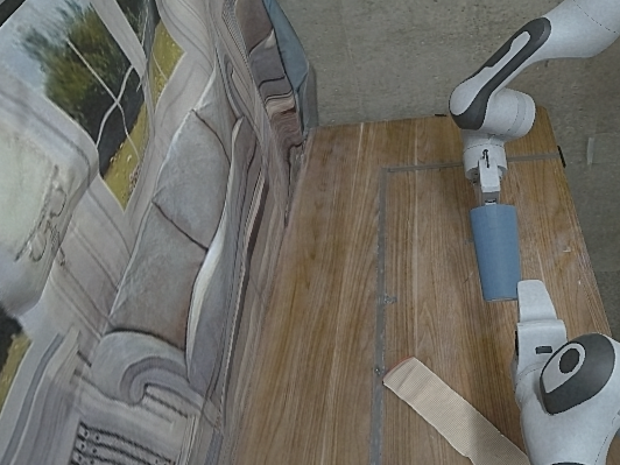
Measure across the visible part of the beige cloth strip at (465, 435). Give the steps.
Physical size ≈ 7.6 cm
Edges: (454, 448), (483, 416)
Size in pixels = √((483 - 454)² + (448 - 416)²) = 43 px
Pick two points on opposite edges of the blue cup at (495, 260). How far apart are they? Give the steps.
Physical size ≈ 17.7 cm
Edges: (491, 203), (499, 301)
Size in pixels = √((499 - 491)² + (301 - 203)²) = 98 px
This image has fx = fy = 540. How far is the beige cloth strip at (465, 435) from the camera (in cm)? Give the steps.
Depth = focal length · physical size / size in pixels = 540 · 7.6 / 43 = 95.4 cm
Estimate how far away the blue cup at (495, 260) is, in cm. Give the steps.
Depth = focal length · physical size / size in pixels = 540 · 17.7 / 98 = 97.5 cm
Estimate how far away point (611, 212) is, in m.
1.92
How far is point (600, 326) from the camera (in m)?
1.09
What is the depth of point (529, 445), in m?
0.63
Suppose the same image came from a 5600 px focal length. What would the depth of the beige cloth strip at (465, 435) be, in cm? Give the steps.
Depth = focal length · physical size / size in pixels = 5600 · 7.6 / 43 = 989.8 cm
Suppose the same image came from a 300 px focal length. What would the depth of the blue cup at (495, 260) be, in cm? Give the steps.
Depth = focal length · physical size / size in pixels = 300 · 17.7 / 98 = 54.2 cm
